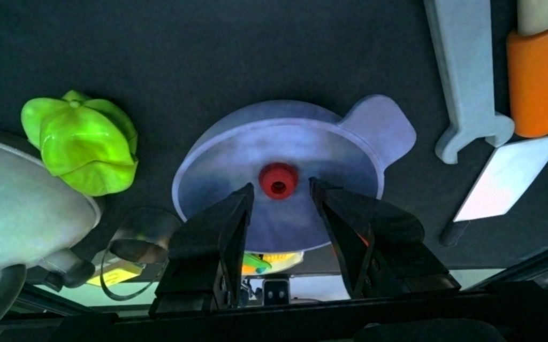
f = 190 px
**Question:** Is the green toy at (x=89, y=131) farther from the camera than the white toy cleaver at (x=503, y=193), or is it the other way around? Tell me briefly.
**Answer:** The white toy cleaver, by depth.

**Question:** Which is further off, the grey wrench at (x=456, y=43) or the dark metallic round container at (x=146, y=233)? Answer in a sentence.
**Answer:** The dark metallic round container is more distant.

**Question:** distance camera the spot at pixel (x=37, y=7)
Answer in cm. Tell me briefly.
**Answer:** Estimated at 9.1 cm.

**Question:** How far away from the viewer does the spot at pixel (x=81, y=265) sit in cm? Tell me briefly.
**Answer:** Roughly 15.8 cm.

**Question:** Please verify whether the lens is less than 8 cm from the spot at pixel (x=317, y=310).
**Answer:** Yep.

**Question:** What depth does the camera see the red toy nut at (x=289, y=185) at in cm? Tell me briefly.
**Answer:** About 15.2 cm from the camera.

